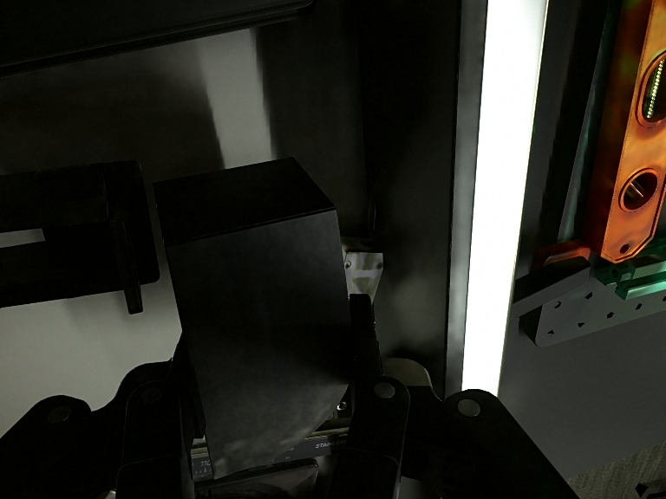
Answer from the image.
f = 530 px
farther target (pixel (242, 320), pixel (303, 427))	pixel (303, 427)
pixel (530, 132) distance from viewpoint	13.2 centimeters
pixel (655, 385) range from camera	48.8 centimeters
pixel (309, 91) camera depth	18.6 centimeters
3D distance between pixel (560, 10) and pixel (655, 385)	38.0 centimeters
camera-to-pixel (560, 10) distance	25.8 centimeters
